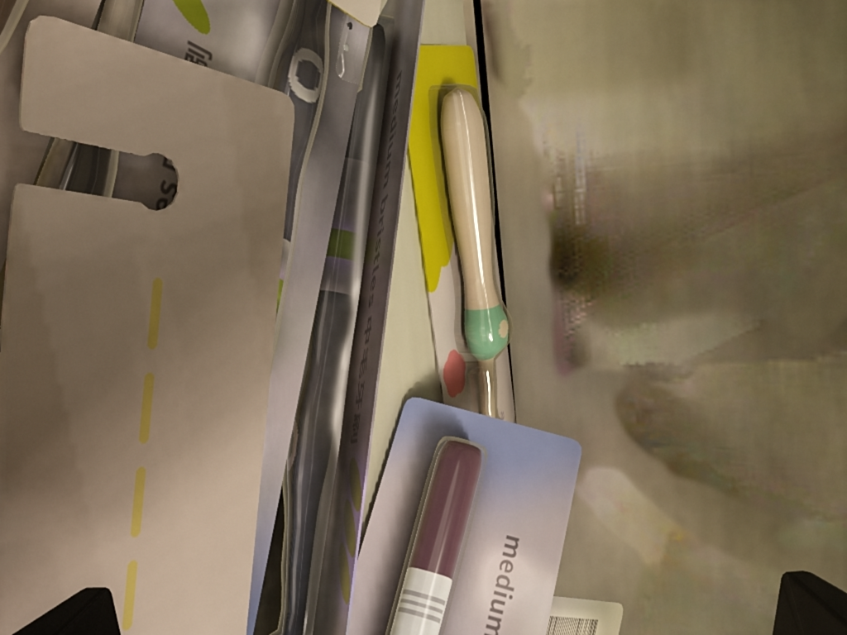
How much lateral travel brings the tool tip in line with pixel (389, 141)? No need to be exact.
left: 0.01 m
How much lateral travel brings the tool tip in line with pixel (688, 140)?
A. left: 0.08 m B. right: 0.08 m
B.
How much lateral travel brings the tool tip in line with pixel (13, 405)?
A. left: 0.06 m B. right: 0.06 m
A.
